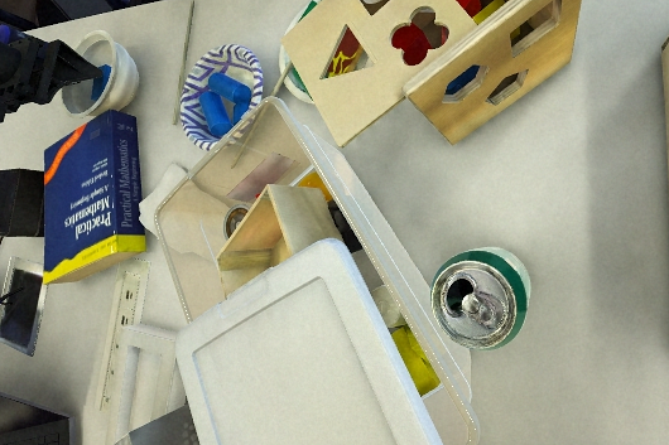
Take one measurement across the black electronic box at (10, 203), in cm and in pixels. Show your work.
Physical span ≈ 12.0 cm
Edges: (10, 168), (10, 236)
Apparent span = 236 - 168 = 68 px
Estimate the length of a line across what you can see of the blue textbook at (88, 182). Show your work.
Physical span ≈ 24.8 cm
Edges: (84, 124), (95, 273)
Apparent span = sqrt((95 - 84)^2 + (273 - 124)^2) = 149 px
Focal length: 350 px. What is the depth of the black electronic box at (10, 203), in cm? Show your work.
Distance from the camera = focal length * physical span / apparent span = 350 * 12.0 / 68 = 61.8 cm
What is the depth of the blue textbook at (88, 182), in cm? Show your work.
Distance from the camera = focal length * physical span / apparent span = 350 * 24.8 / 149 = 58.3 cm
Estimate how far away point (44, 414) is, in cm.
52.4
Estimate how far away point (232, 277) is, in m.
0.377
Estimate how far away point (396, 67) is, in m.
0.257
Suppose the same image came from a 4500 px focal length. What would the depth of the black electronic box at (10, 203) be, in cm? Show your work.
Distance from the camera = focal length * physical span / apparent span = 4500 * 12.0 / 68 = 794.1 cm
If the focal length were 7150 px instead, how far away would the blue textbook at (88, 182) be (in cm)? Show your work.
Distance from the camera = focal length * physical span / apparent span = 7150 * 24.8 / 149 = 1190.1 cm
